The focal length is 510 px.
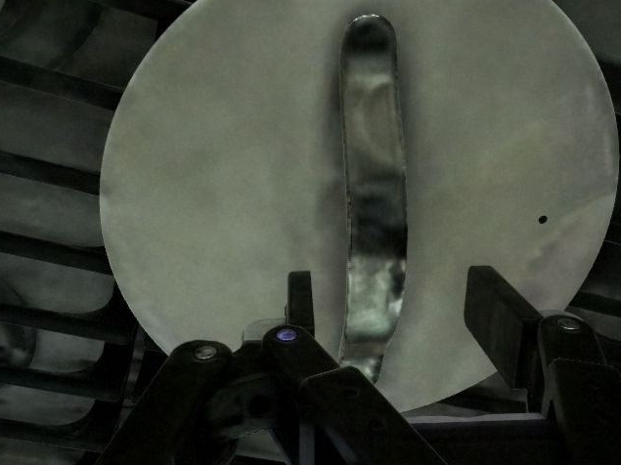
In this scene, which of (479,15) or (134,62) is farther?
(134,62)

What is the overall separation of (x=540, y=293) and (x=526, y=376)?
0.326 feet

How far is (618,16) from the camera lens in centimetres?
21.7

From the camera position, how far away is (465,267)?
215 millimetres

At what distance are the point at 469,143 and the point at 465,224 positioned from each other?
0.108 ft

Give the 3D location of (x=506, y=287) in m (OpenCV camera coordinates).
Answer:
(0.056, 0.016, 0.150)

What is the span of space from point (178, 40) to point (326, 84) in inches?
2.01

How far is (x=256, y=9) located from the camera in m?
0.165

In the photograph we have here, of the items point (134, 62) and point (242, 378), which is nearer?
point (242, 378)

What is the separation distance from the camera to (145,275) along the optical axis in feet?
0.667

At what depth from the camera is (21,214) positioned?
0.264m

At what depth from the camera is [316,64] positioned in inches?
6.85

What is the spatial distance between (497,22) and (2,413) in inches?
13.75

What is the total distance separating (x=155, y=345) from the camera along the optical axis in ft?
0.764

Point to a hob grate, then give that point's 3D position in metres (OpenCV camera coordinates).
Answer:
[103, 383], at (-0.100, 0.073, 0.244)

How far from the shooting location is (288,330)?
0.403ft

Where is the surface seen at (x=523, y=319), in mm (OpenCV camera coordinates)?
(54, 22, 133)

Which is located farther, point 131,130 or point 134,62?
point 134,62
